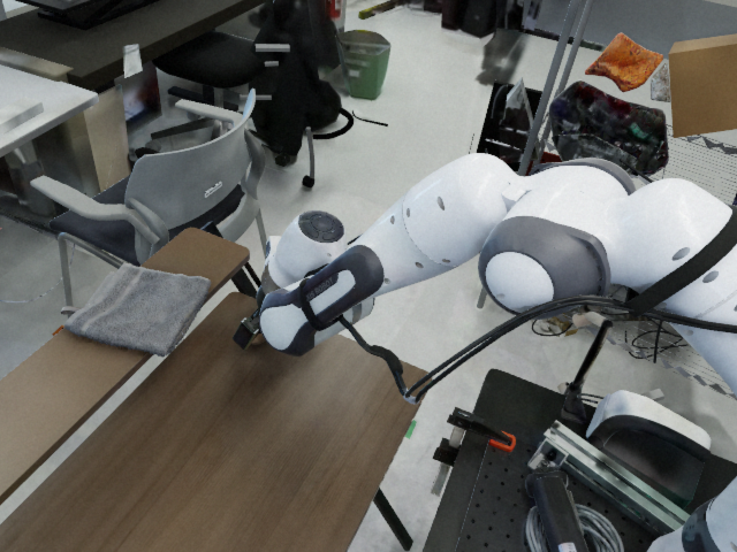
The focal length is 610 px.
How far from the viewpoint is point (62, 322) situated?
2.08 metres

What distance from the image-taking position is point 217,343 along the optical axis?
3.775 ft

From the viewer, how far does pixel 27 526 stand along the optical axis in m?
0.86

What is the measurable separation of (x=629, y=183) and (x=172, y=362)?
822 millimetres

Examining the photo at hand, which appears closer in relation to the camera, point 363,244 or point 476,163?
point 476,163

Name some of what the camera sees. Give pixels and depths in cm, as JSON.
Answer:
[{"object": "grey cloth", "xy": [149, 326], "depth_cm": 97.5}, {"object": "black cylinder", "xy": [562, 515], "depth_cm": 81.9}, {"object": "chair", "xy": [185, 182], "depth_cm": 157.0}]

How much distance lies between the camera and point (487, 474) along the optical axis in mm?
917

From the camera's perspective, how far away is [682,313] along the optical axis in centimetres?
54.1

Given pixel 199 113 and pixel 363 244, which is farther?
pixel 199 113

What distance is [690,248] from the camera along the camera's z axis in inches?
20.39

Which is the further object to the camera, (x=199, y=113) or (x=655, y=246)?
(x=199, y=113)

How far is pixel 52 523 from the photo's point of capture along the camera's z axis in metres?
0.87

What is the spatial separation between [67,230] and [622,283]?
158.4 cm

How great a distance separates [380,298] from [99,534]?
155.2 cm

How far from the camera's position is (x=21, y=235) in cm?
238.7

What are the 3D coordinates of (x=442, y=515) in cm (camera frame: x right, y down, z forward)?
(10.6, 34.2, 87.3)

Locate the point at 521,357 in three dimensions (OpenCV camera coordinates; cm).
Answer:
(54.3, 28.9, 218.0)

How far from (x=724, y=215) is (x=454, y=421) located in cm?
54.7
